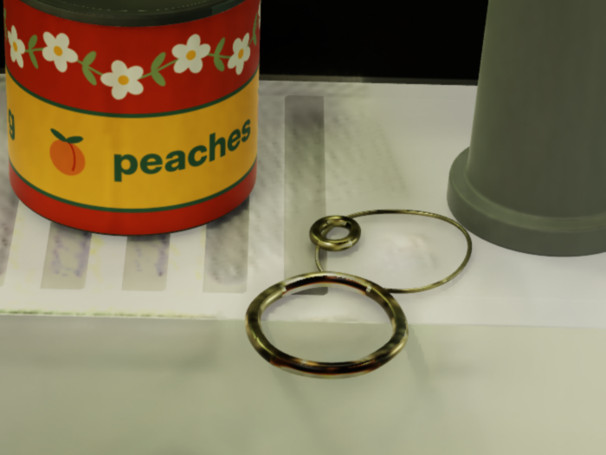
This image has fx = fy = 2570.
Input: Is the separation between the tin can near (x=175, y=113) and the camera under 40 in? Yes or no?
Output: yes
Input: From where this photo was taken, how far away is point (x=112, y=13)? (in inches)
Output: 22.5 in.
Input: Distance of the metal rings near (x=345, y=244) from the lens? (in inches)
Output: The metal rings near (x=345, y=244) sits about 23.5 in away.
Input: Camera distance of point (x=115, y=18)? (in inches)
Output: About 22.5 in.
